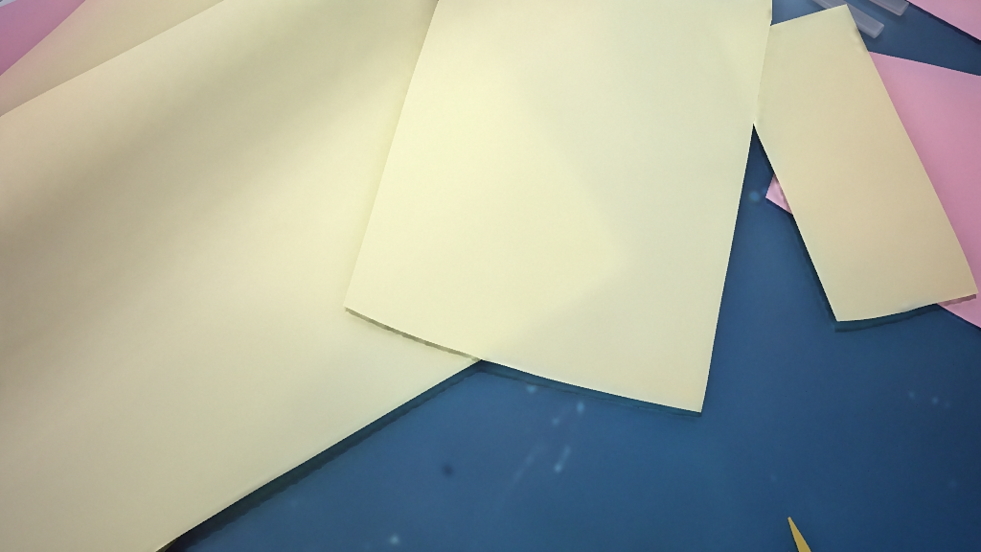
**Question:** How far would I have to move to get from the clear glue stick at pixel (x=859, y=18) to the pale yellow paper sheet at pixel (x=843, y=133) in a straight line?
A) 1 centimeter
B) 6 centimeters
C) 4 centimeters
D) 2 centimeters
**Answer:** B)

**Question:** What distance is the pale yellow paper sheet at pixel (x=843, y=133) from the camera at?
A) 25 centimeters
B) 16 centimeters
C) 40 centimeters
**Answer:** C)

**Question:** How far into the scene is the clear glue stick at pixel (x=859, y=18), counting from the camera?
A) 42 centimeters
B) 122 centimeters
C) 209 centimeters
D) 72 centimeters
**Answer:** A)

**Question:** How much jaw opening does the pale yellow paper sheet at pixel (x=843, y=133) require?
A) 11 centimeters
B) 6 centimeters
**Answer:** B)

